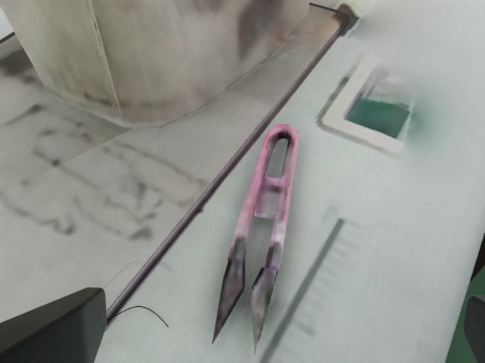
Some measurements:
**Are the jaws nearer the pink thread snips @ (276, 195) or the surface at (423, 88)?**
The pink thread snips @ (276, 195)

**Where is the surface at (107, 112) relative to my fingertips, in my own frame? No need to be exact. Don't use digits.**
Left: eight centimetres, then up: four centimetres, then forward: thirteen centimetres

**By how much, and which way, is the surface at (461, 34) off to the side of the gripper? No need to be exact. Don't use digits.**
Right: twelve centimetres

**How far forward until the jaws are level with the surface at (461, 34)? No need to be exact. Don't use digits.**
Nineteen centimetres

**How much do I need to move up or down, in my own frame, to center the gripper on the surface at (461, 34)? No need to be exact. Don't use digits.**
Up: eight centimetres

